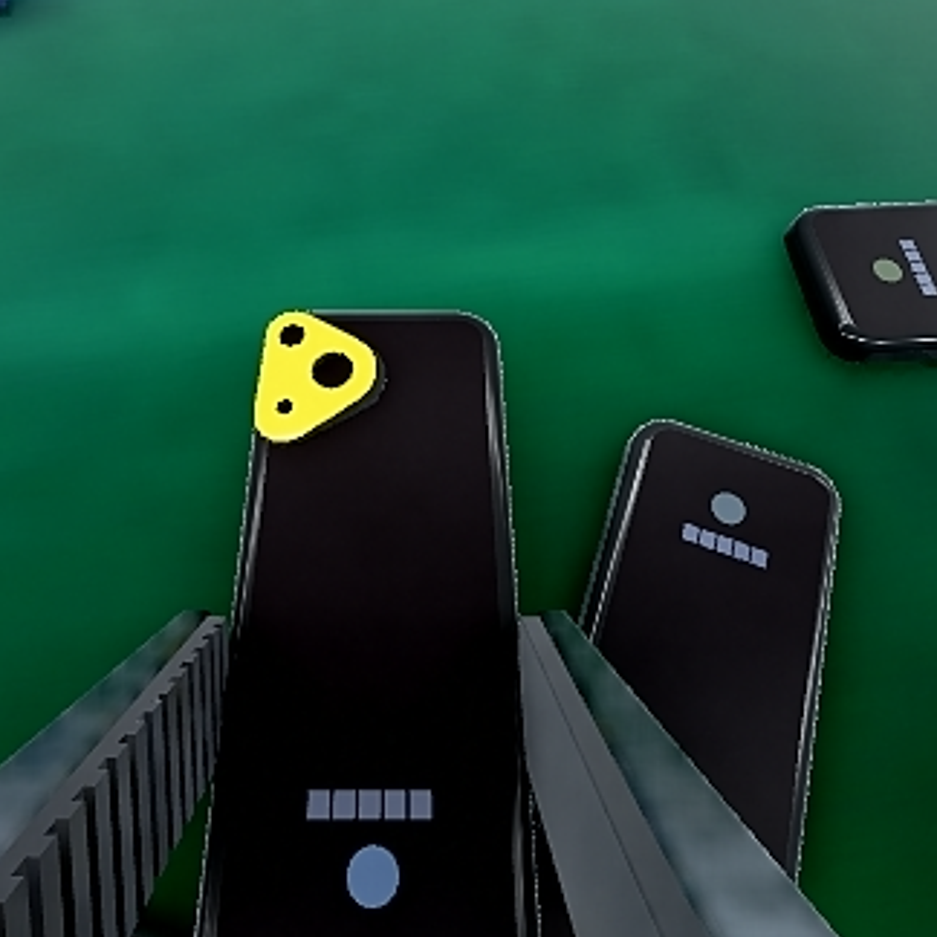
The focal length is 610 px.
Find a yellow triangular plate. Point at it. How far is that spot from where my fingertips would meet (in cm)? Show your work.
Where the fingertips would meet: pixel (374, 672), depth ≈ 10.0 cm
Yellow triangular plate: pixel (281, 377), depth ≈ 11.5 cm
Forward = object depth - fingertip depth = 11.5 - 10.0 = 1.5 cm
Right of the fingertips ≈ -1.8 cm
Down from the fingertips ≈ -4.9 cm
Distance = sqrt(forward^2 + right^2 + down^2) = sqrt(1.5^2 + (-1.8)^2 + (-4.9)^2) = 5.4 cm
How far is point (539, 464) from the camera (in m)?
0.149
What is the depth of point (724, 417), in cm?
15.4
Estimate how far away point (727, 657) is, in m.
0.123
